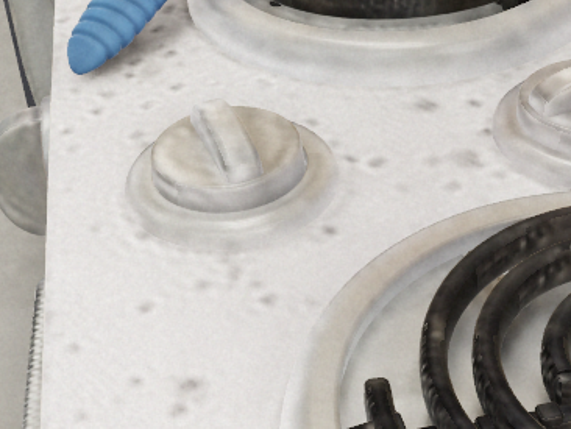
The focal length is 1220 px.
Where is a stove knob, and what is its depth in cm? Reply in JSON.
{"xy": [253, 161], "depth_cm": 28.8}
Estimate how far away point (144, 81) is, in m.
0.357
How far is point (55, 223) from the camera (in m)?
0.302
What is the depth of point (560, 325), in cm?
22.5
